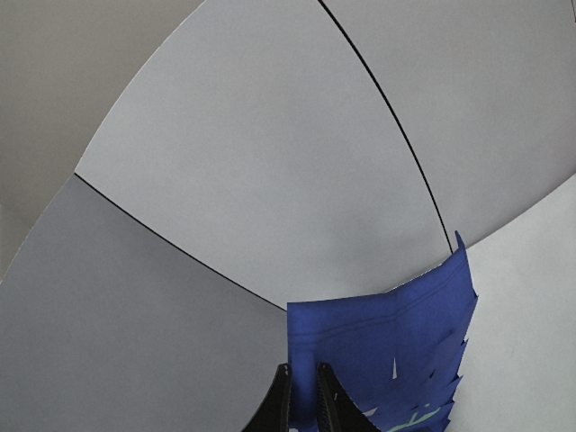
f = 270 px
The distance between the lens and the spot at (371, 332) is 0.149 m.
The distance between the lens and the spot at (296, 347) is 0.118 m.
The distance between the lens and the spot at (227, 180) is 0.353 m.
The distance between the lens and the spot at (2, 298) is 0.160 m.
